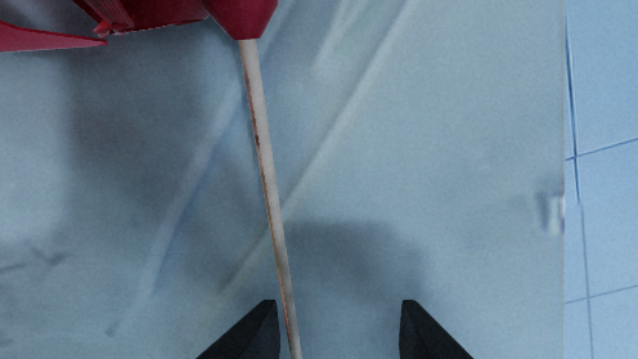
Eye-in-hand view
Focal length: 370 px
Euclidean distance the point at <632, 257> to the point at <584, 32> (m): 0.561
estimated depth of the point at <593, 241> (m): 0.835
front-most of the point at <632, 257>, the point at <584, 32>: point at <584, 32>
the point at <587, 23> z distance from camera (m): 0.692
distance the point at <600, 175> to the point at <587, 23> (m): 0.323
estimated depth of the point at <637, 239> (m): 0.825
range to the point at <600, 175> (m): 0.783
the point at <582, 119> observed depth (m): 0.748
